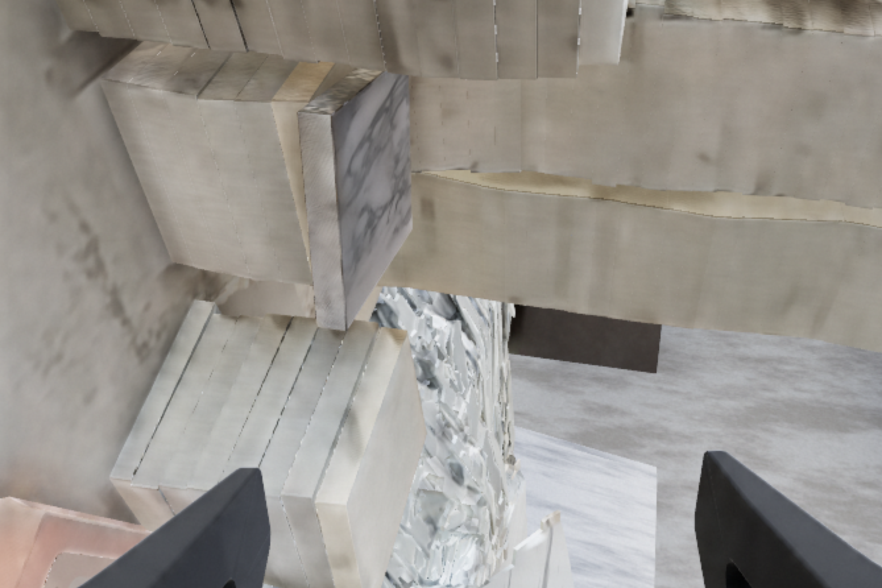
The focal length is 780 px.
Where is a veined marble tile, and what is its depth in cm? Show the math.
Pixel: (342, 201)
Endpoints: (352, 69), (357, 313)
Span in the image = sqrt((357 - 352)**2 + (313 - 69)**2) = 244 px
Real span ~ 10.8 cm
Distance from the camera = focal length * real span / span in the image = 780 * 10.8 / 244 = 34.5 cm
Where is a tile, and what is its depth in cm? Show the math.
Pixel: (373, 456)
Endpoints: (335, 586), (408, 340)
Span in the image = sqrt((408 - 335)**2 + (586 - 340)**2) = 257 px
Real span ~ 12.4 cm
Distance from the camera = focal length * real span / span in the image = 780 * 12.4 / 257 = 37.6 cm
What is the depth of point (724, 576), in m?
0.100
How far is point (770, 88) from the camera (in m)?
0.396
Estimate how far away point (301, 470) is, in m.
0.349
